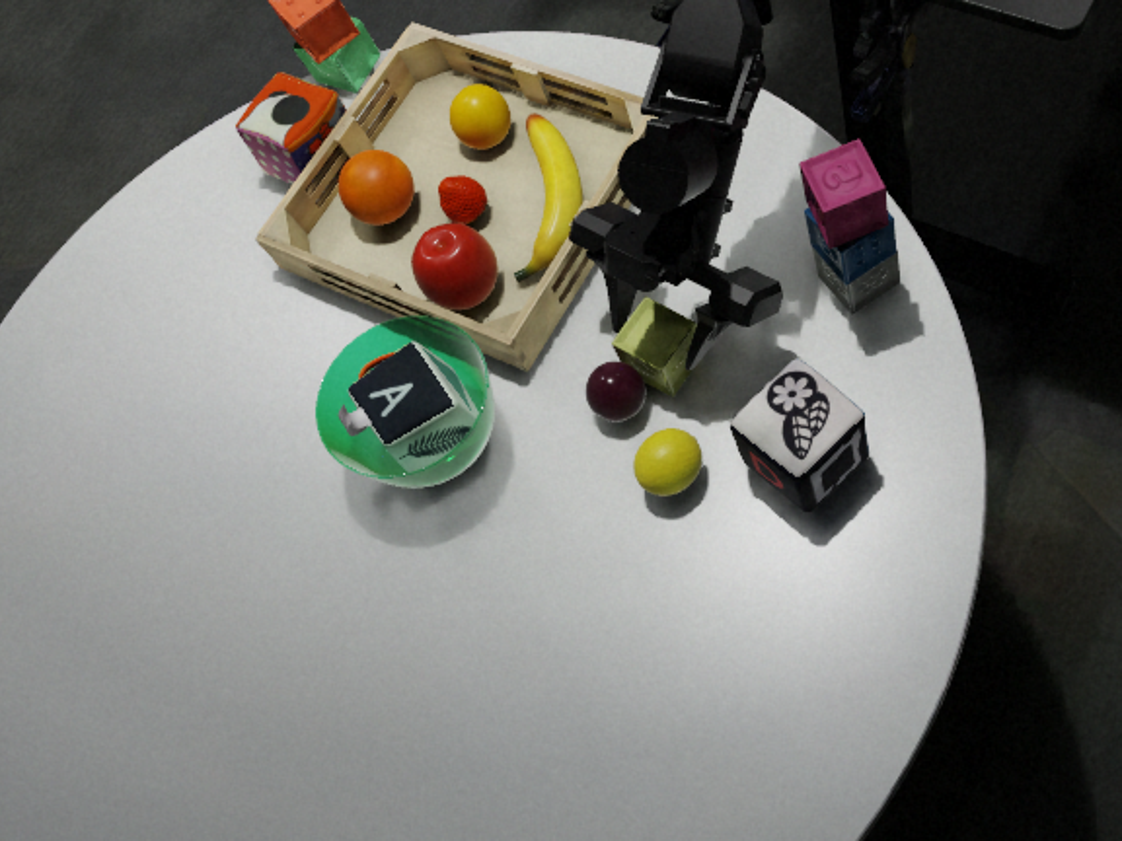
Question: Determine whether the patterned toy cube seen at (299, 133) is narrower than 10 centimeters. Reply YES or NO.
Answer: YES

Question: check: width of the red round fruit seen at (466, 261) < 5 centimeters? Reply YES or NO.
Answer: NO

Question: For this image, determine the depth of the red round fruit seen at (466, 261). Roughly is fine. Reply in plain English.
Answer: Close to 112 centimeters.

